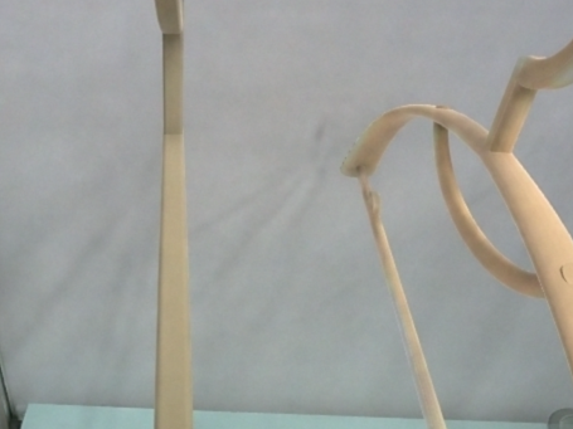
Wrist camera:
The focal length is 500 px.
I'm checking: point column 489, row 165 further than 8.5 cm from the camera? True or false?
True.
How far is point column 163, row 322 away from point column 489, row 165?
Approx. 13.3 cm.
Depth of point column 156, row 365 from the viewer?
Approx. 10.2 cm.
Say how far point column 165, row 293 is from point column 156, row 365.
Approx. 1.9 cm.
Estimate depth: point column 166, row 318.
Approx. 11.0 cm.
